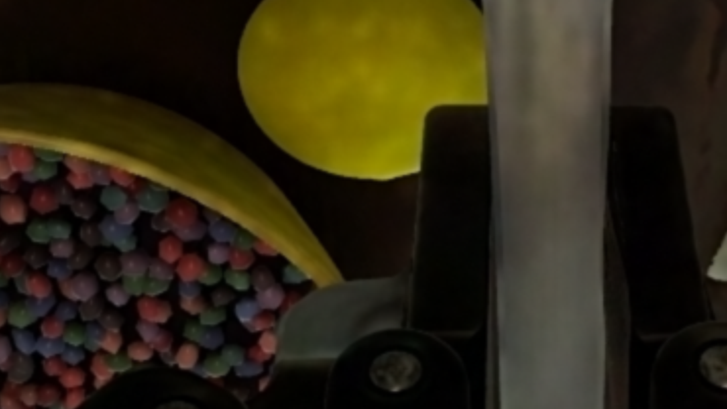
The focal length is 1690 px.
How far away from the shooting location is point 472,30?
1.121 feet

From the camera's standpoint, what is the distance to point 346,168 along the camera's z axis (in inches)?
13.60

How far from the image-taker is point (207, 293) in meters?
0.386

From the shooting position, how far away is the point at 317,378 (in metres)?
0.149

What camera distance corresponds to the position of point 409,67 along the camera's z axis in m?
0.332

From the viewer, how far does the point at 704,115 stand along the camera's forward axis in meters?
0.380

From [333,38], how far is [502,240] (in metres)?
0.153

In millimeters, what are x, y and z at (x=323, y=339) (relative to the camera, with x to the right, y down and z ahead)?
(-4, 12, 153)

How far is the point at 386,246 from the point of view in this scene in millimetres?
409

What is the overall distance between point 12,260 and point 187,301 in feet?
0.127

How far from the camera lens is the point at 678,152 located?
0.550ft

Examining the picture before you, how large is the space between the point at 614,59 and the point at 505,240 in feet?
0.648

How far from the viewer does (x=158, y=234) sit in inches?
14.81

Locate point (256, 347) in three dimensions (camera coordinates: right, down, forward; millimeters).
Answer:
(-24, 33, 392)

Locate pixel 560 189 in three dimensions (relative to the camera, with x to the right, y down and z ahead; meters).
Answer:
(0.021, -0.002, 0.180)
